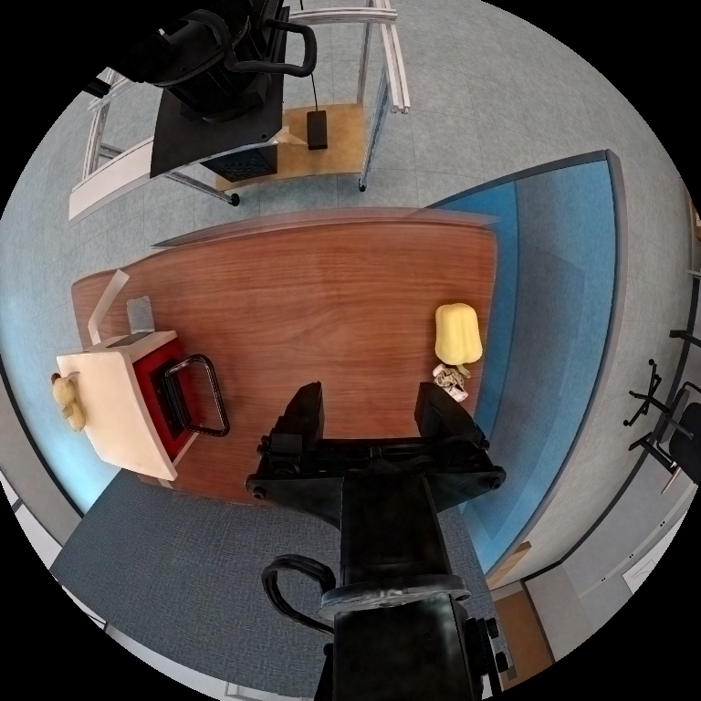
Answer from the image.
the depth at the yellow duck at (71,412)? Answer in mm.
About 157 mm from the camera.

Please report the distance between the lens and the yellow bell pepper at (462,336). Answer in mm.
About 225 mm from the camera.

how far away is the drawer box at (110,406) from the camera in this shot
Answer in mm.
Approximately 177 mm.

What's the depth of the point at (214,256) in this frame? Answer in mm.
Looks like 232 mm.

